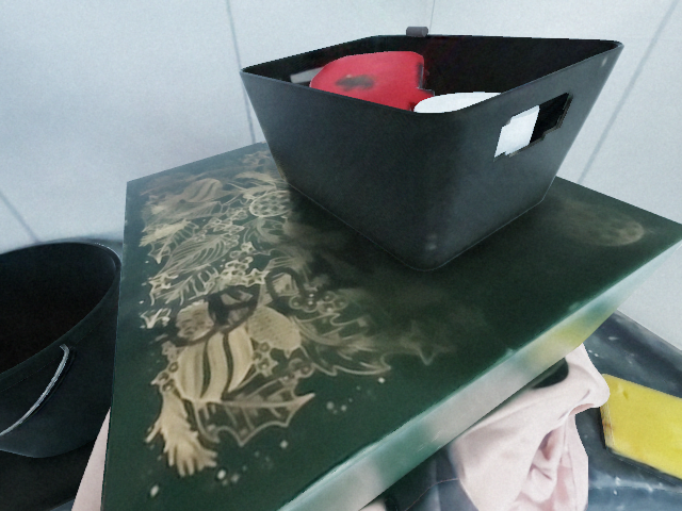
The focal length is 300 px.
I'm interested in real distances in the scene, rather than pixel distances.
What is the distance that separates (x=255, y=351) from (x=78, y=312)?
0.55 metres

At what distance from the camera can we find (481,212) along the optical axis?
0.12 meters

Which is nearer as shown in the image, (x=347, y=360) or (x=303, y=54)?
(x=347, y=360)

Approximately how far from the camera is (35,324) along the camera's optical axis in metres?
0.46

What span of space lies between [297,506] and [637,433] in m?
0.34

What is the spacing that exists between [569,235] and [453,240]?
61 mm

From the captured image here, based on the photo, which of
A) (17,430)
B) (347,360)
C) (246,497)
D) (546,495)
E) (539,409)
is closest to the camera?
(246,497)

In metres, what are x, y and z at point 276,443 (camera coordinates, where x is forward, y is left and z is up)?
(0.087, 0.019, -0.054)

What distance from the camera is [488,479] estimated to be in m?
0.18

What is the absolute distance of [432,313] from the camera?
0.11m

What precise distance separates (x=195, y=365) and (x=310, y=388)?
44 mm

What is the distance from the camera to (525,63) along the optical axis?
0.14m

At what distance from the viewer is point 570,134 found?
12.5 centimetres

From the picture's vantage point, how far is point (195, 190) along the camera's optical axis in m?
0.22

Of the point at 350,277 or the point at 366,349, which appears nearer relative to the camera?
the point at 366,349

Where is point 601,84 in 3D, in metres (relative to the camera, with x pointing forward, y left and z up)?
(0.115, -0.099, 0.065)

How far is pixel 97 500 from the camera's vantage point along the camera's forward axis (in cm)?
17.8

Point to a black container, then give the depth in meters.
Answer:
(344,148), 0.119 meters
